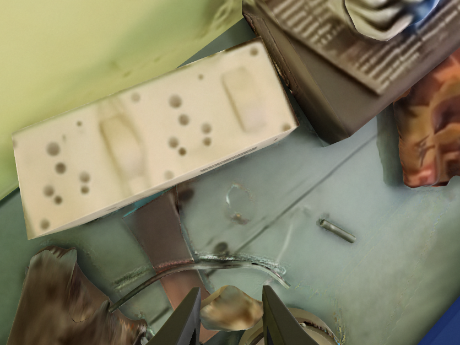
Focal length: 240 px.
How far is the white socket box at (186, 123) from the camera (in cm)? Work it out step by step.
True size ≈ 19.5 cm
Edge pixels: (19, 189), (283, 86)
Size in the image = √((283 − 19)² + (189 − 86)²) = 283 px
Depth = focal length × true size ÷ size in the image = 240 × 19.5 ÷ 283 = 16.5 cm
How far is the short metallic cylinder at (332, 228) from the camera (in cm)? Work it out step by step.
True size ≈ 3.4 cm
Edge pixels: (320, 221), (355, 241)
Size in the image = √((355 − 320)² + (241 − 221)²) = 40 px
Depth = focal length × true size ÷ size in the image = 240 × 3.4 ÷ 40 = 20.4 cm
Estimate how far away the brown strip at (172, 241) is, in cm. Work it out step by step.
True size ≈ 6.5 cm
Edge pixels: (148, 202), (186, 264)
Size in the image = √((186 − 148)² + (264 − 202)²) = 73 px
Depth = focal length × true size ÷ size in the image = 240 × 6.5 ÷ 73 = 21.4 cm
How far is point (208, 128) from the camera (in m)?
0.17
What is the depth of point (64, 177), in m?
0.17
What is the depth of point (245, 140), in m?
0.17
